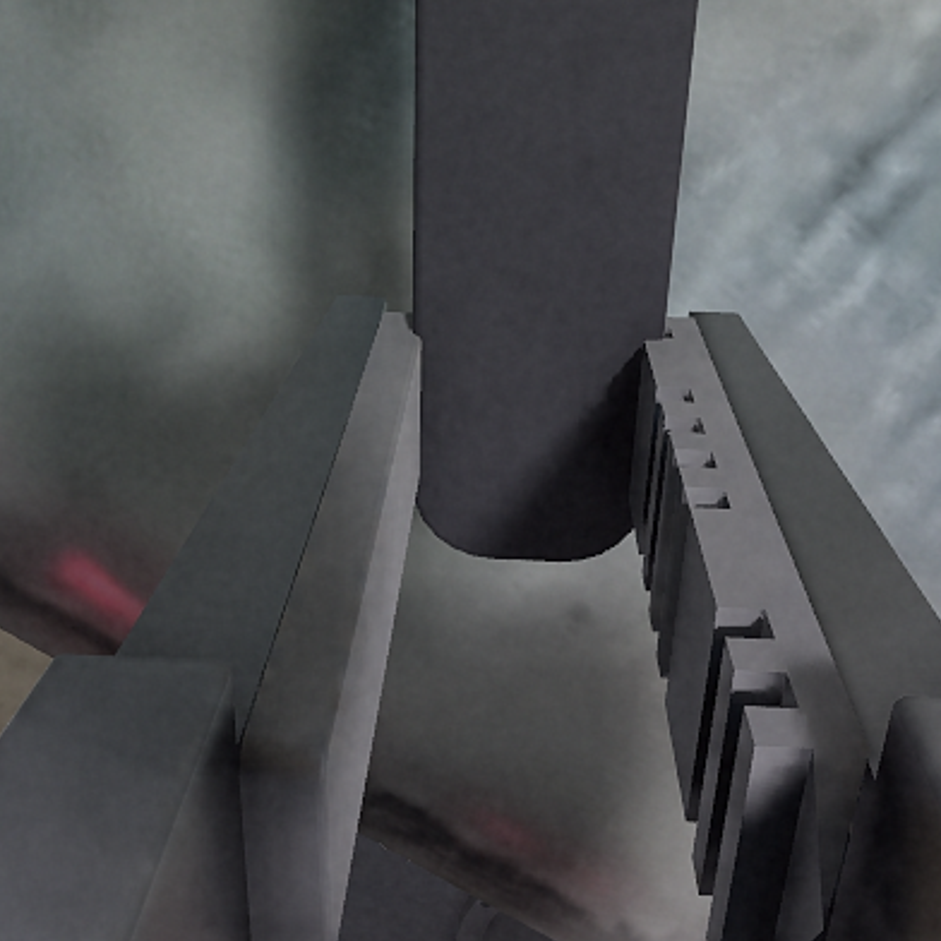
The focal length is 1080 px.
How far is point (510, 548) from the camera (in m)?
0.078
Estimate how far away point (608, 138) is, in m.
0.067
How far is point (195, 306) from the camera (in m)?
0.145
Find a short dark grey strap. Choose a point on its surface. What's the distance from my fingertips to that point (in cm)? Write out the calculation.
Where the fingertips would meet: pixel (532, 383), depth ≈ 7.9 cm
Short dark grey strap: pixel (546, 49), depth ≈ 6.5 cm
Ahead = object depth − fingertip depth = 6.5 − 7.9 = -1.4 cm
Right of the fingertips ≈ 0.0 cm
Down from the fingertips ≈ -2.0 cm
Total distance = √(ahead² + right² + down²) = √((-1.4)² + 0.0² + (-2.0)²) = 2.4 cm
